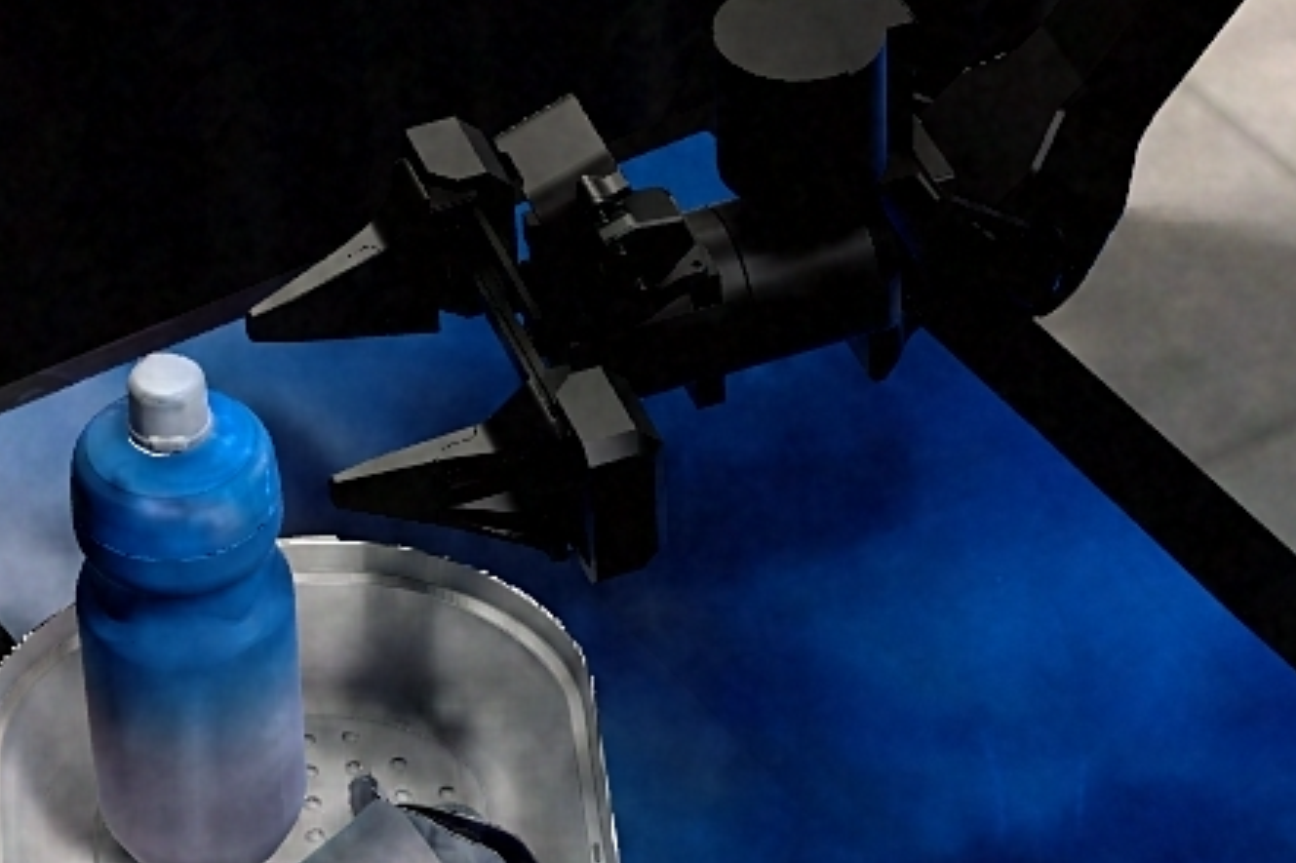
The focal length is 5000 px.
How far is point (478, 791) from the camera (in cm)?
179.0
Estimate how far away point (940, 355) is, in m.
1.973
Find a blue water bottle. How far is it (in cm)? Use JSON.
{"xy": [176, 785], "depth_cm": 171.2}
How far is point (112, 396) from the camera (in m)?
1.957
